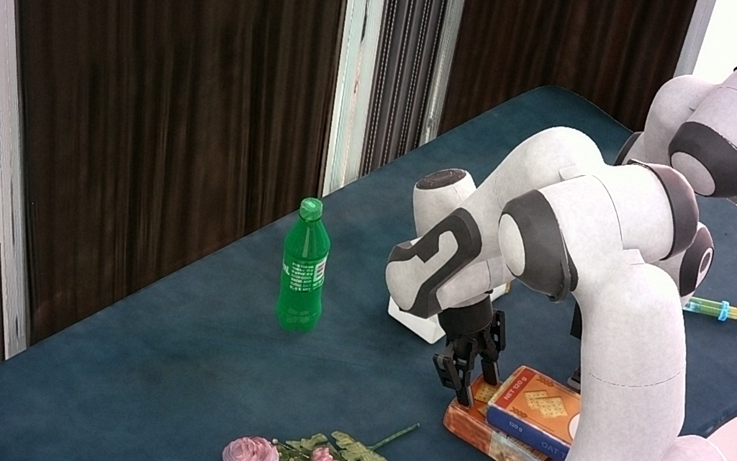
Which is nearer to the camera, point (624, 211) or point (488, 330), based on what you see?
point (624, 211)

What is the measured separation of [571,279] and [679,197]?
149 millimetres

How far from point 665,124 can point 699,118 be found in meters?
0.097

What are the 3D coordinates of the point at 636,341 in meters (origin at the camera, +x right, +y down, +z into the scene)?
(0.275, 0.113, 1.848)

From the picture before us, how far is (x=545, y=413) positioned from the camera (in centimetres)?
244.4

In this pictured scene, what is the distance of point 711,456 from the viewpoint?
201.1 cm

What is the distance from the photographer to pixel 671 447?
2.010 metres

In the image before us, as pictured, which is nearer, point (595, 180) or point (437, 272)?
point (595, 180)

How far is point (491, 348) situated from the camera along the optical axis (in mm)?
2481

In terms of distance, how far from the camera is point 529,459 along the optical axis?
2441 millimetres

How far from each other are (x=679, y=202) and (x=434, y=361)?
0.614 metres

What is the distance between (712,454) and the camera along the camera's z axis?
2.013m

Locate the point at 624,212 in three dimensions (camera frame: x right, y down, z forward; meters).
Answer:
(0.267, -0.019, 1.882)

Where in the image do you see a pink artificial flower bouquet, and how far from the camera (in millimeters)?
(260,452), 2383 millimeters

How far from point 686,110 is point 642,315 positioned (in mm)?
498

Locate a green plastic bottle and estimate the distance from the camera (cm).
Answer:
(303, 243), 253.2 cm

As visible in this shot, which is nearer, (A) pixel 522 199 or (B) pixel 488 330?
(A) pixel 522 199

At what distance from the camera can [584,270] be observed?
187.2cm

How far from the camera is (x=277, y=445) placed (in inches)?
95.85
